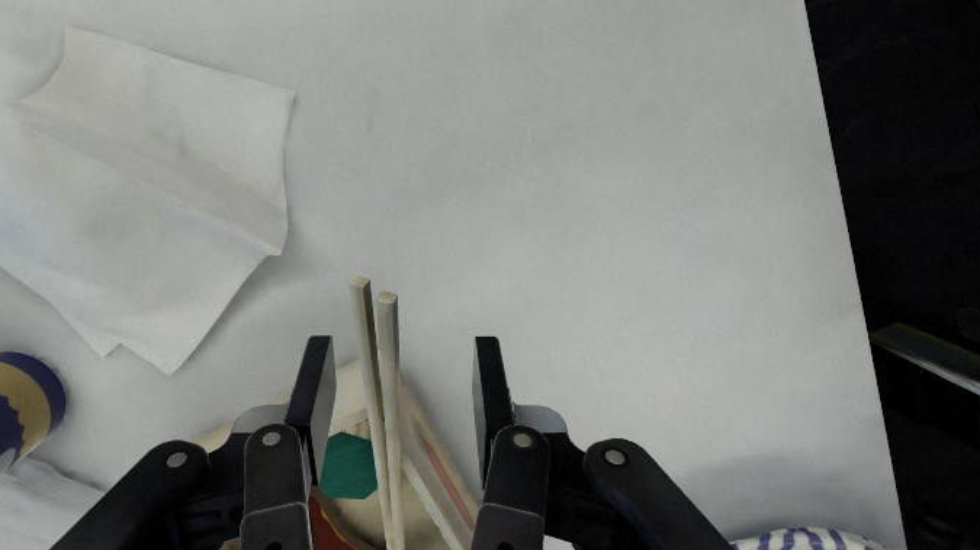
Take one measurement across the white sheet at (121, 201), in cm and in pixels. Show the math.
True size ≈ 14.2 cm
Opposite edges: (82, 336), (165, 55)
Apparent size = √((165 − 82)² + (336 − 55)²) = 293 px
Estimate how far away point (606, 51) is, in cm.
24.9
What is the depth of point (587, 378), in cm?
28.3
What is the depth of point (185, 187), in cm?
22.8
